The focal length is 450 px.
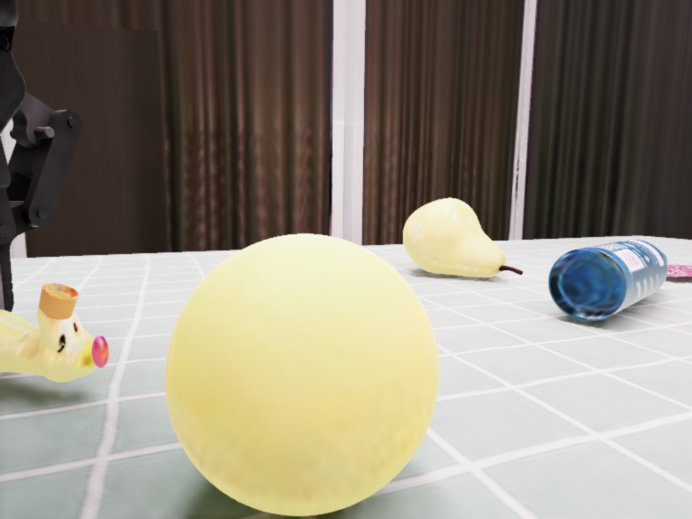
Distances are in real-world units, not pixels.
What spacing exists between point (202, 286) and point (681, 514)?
12.3 cm

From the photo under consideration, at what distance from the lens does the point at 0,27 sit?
18.8cm

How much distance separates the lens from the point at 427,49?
80.8cm

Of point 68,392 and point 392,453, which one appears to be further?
point 68,392

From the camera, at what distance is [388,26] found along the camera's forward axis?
2.451ft

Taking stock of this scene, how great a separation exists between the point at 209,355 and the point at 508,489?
0.084 metres

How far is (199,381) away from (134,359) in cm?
13.7

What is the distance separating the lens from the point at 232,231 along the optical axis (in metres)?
0.716

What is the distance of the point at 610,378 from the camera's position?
0.607 ft

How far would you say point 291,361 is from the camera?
0.079 metres

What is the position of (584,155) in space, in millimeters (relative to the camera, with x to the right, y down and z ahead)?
(511, -223, 970)

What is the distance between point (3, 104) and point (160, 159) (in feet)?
1.700

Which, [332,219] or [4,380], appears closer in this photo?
[4,380]

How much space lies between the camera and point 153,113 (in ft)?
2.210

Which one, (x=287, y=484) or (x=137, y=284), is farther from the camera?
(x=137, y=284)

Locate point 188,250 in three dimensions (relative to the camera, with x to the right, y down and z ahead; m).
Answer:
(-0.246, -0.015, 0.709)

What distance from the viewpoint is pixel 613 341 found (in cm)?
23.2
